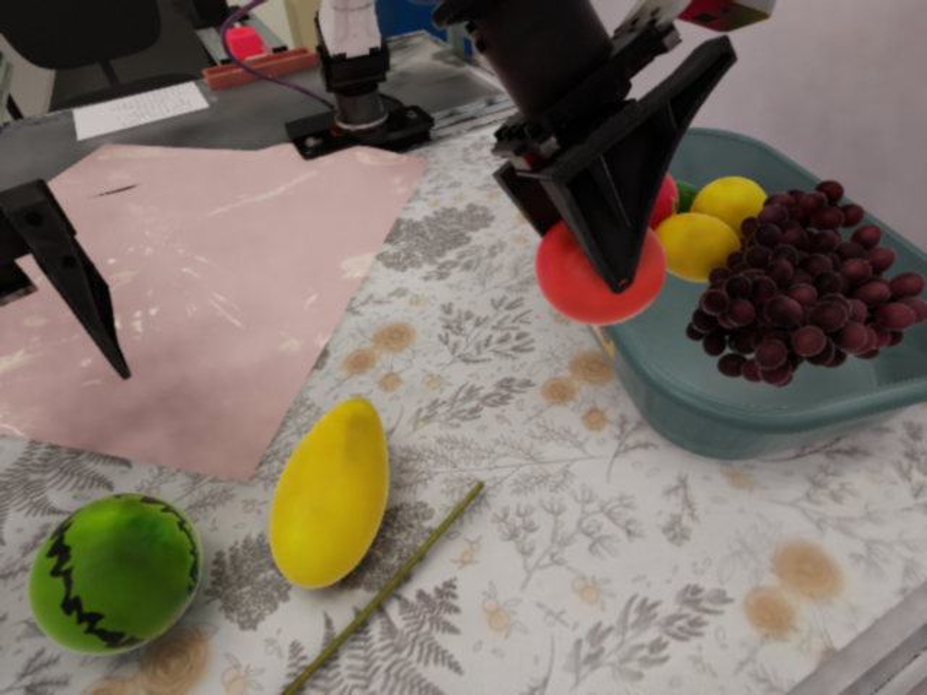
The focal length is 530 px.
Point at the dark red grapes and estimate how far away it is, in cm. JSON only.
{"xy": [801, 296], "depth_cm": 36.5}
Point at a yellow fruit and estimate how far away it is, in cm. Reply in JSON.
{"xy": [341, 521], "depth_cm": 31.4}
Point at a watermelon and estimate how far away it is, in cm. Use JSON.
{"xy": [131, 598], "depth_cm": 28.0}
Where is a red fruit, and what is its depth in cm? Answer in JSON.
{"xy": [556, 272], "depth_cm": 30.3}
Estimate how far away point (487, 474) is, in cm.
39.3
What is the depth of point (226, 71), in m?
0.98
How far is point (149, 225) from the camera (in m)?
0.66
